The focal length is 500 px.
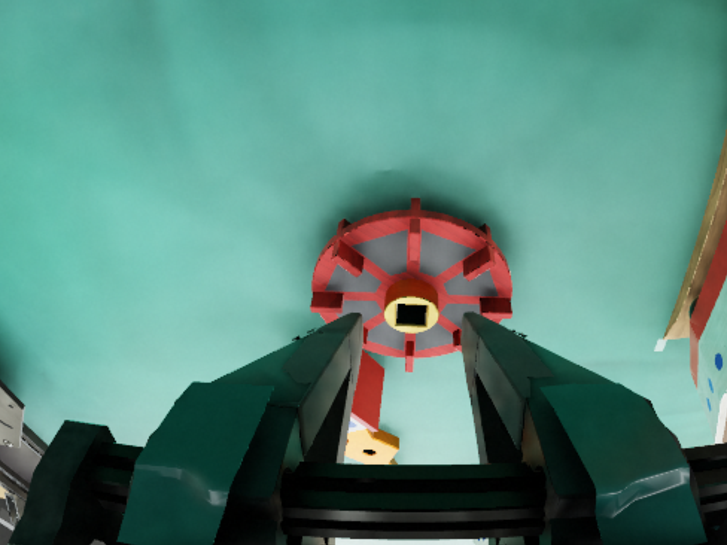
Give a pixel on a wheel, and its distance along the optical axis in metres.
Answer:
[456,265], 0.155 metres

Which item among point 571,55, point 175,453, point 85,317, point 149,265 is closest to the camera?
point 175,453

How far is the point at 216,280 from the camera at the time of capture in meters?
0.188

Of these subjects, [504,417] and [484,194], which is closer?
[504,417]

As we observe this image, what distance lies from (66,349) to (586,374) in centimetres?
25.1

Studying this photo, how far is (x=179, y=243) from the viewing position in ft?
0.578

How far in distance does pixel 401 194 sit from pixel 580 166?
5.6 cm

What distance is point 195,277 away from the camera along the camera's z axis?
0.188 m

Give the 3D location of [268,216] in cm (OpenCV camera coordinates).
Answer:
(-3.2, -1.9, 16.4)

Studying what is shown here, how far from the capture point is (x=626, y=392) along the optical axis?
0.249 feet

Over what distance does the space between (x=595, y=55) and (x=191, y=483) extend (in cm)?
13.4

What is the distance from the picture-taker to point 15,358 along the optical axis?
247mm

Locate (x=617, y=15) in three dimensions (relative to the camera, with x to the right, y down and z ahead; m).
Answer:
(0.064, -0.068, 0.106)

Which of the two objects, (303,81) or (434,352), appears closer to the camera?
(303,81)

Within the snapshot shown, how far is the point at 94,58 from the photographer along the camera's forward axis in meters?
0.128

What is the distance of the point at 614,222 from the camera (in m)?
0.152

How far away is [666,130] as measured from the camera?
126 mm
